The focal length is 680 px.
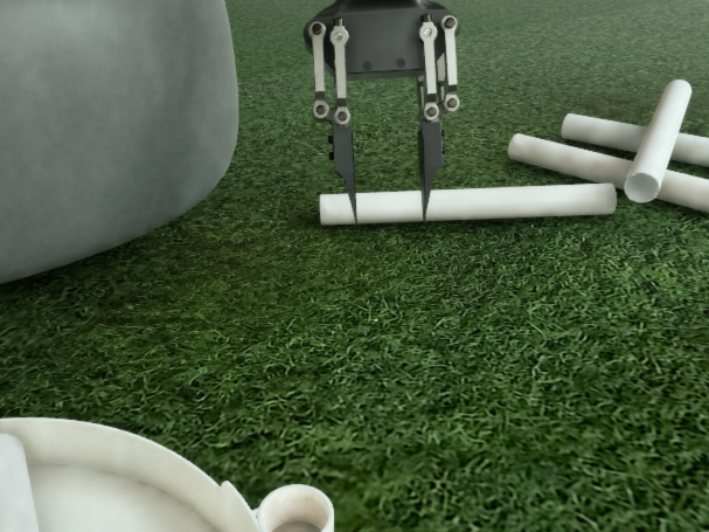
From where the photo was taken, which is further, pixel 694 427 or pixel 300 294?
pixel 300 294

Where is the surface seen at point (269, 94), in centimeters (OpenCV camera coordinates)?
(-12.9, -26.1, 102.1)

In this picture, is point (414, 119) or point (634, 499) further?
point (414, 119)

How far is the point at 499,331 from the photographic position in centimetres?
50.9

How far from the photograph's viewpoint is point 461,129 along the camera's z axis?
0.866m

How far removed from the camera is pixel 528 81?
1.030 m

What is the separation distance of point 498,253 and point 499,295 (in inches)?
2.65

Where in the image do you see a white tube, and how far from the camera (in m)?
(648, 158), 0.623 m

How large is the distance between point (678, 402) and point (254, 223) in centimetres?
40.1

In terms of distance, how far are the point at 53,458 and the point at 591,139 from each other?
0.655 m

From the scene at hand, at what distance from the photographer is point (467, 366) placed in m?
0.474

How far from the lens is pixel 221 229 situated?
25.80 inches

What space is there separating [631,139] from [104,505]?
2.142 feet

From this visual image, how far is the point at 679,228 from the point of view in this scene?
2.070ft

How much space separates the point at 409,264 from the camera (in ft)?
1.950

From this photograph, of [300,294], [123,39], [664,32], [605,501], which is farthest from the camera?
[664,32]

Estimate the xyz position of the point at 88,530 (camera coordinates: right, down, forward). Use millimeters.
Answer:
(-139, 138, 355)

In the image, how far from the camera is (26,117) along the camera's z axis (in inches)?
16.56
